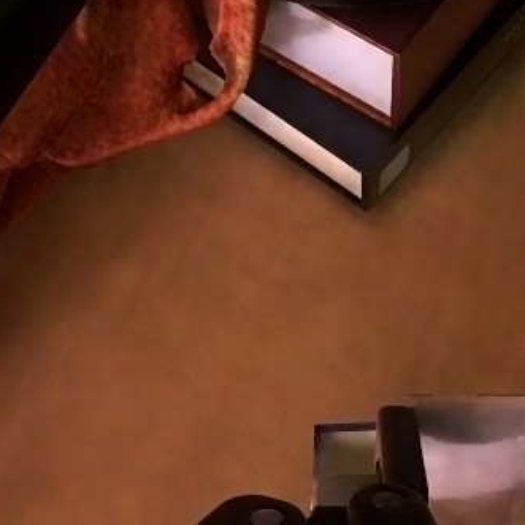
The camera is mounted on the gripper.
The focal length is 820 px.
lateral and vertical fingertip move to the book at (324, 153) (m) = left 0.04, up 0.04
TCP to the book at (324, 153) along tool axis (m) = 0.19
